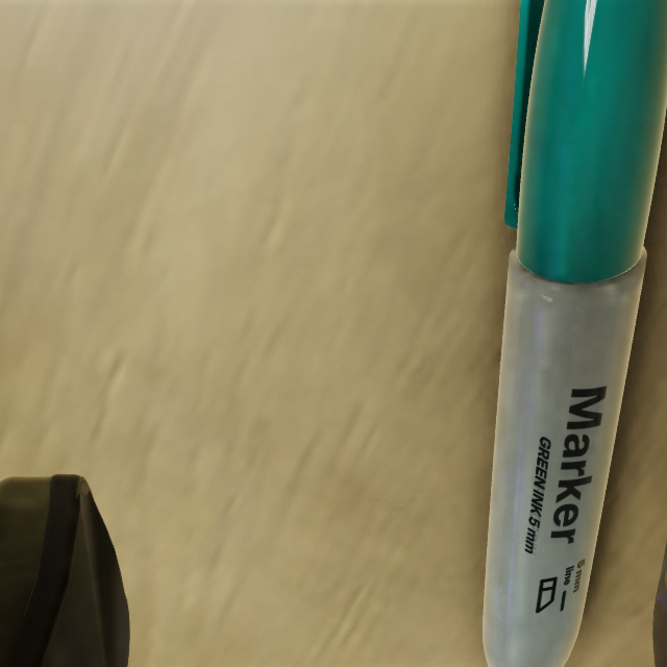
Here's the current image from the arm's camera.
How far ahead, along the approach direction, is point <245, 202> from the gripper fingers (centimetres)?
8.4
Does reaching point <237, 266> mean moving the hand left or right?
left
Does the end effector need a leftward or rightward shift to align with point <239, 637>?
left
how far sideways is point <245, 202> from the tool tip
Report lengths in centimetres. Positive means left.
2.6
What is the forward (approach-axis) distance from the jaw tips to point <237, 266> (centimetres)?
8.2
